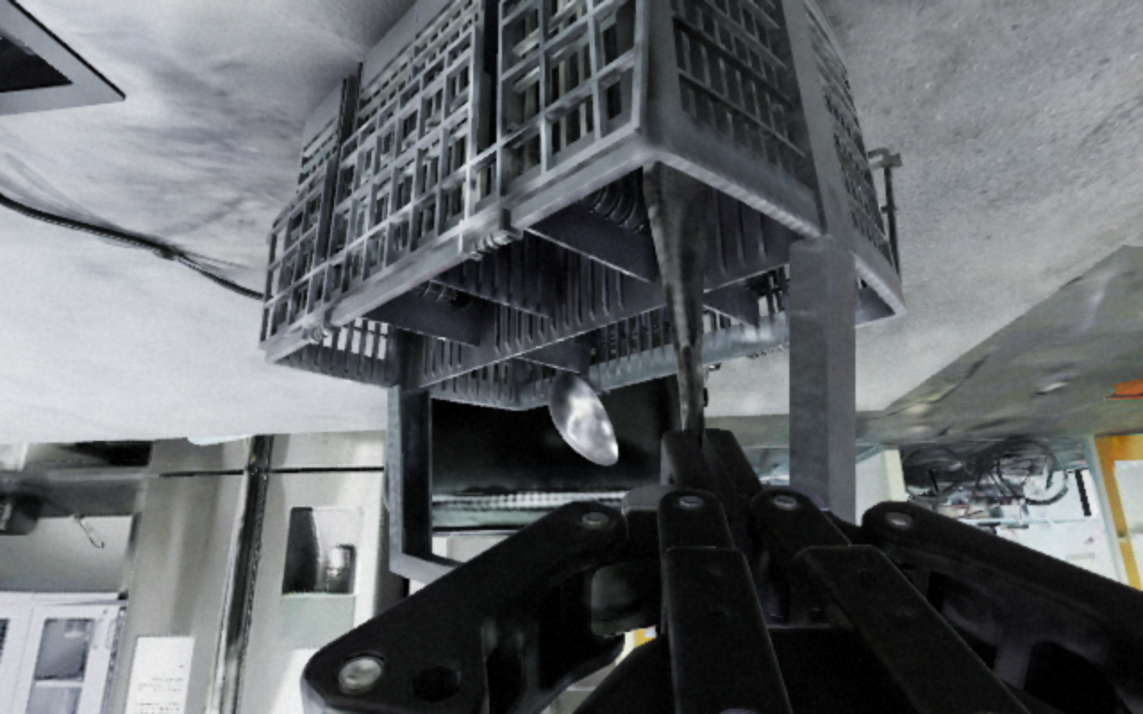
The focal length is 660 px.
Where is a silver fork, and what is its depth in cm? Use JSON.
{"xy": [683, 236], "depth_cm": 18.9}
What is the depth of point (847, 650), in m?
0.09
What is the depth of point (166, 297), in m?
0.52
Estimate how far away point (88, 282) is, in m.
0.49
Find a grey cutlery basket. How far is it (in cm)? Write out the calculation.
Location: (556, 249)
Endpoints: (264, 292), (903, 292)
Size in pixels = 903 - 264 = 639 px
Real size ~ 24.5 cm
Depth = focal length * real size / size in pixels = 660 * 24.5 / 639 = 25.3 cm
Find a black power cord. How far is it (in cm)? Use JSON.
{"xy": [222, 281], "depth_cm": 46.5}
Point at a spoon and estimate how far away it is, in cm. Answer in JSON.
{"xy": [581, 418], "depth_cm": 33.8}
